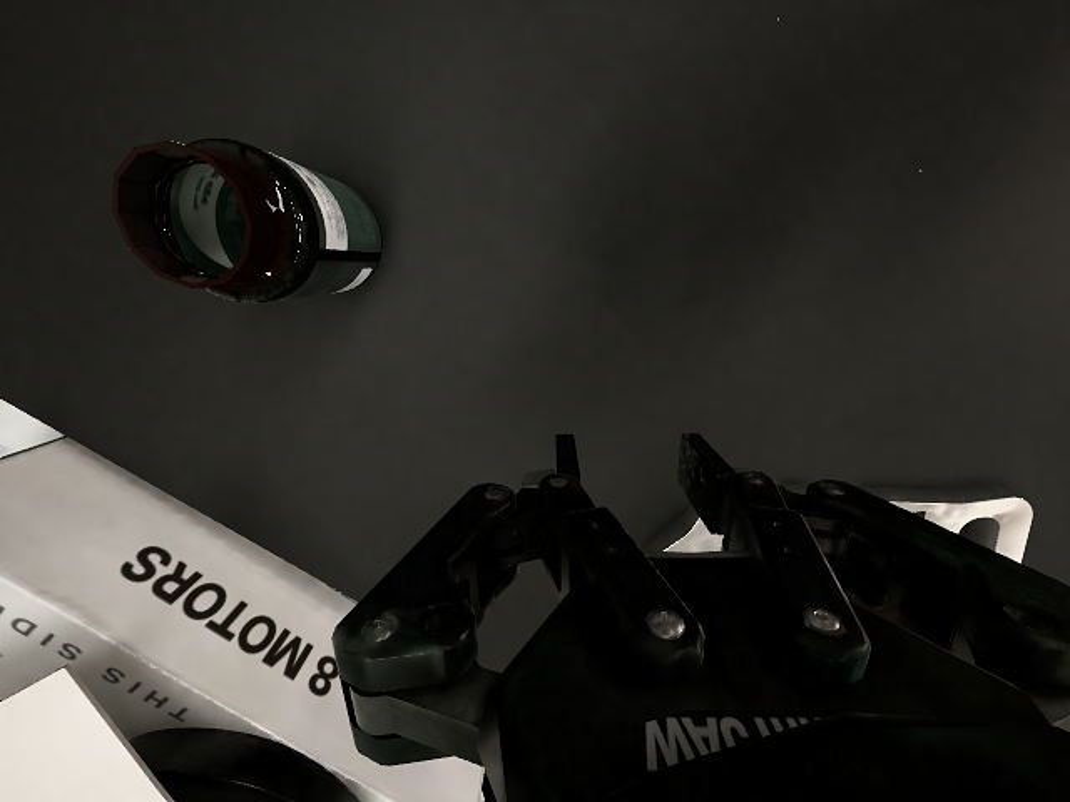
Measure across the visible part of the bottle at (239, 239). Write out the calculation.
Actual size ≈ 6.1 cm
Edges: (222, 297), (266, 152)
Size in the image = √((266 − 222)² + (297 − 152)²) = 152 px
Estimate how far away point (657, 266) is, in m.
0.258
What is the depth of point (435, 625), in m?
0.076
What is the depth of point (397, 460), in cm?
30.1
